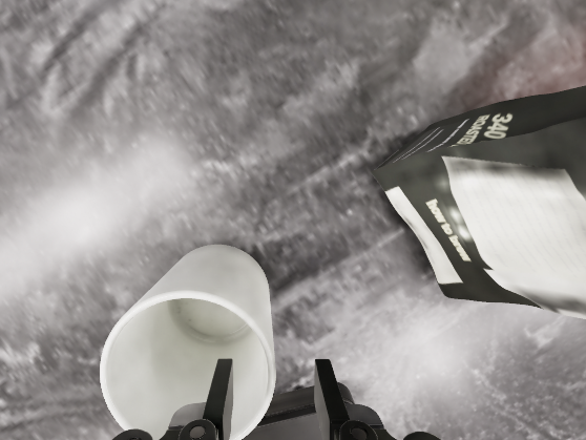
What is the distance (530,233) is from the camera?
15.8 centimetres

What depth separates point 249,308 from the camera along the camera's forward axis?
5.59 inches

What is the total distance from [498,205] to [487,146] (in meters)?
0.034

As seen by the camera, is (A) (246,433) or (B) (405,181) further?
(B) (405,181)

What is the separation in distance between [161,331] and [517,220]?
0.710 feet

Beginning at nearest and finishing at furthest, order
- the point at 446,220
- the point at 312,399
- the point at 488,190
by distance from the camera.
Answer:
the point at 488,190 < the point at 446,220 < the point at 312,399

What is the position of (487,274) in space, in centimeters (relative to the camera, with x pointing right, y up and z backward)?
(11.8, -3.2, -19.7)

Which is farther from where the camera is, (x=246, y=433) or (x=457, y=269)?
(x=457, y=269)

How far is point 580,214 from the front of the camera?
13.1 centimetres

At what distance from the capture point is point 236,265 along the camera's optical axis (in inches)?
7.32

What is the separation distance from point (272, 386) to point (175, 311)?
11.2cm

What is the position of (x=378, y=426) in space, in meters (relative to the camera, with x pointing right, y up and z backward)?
(0.029, -0.072, -0.111)

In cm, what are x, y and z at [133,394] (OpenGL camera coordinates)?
(-8.3, -8.9, -14.9)

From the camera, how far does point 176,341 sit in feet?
0.678

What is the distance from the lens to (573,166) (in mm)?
117

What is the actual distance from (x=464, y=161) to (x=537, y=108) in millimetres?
36

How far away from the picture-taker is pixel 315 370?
0.144m

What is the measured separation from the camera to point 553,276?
0.168 meters

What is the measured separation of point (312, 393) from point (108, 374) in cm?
15.9

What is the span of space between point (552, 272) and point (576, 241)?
33mm

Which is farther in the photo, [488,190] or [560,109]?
[488,190]

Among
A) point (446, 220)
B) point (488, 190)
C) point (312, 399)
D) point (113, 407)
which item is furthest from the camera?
point (312, 399)

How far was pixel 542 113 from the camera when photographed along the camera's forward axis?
0.144 metres
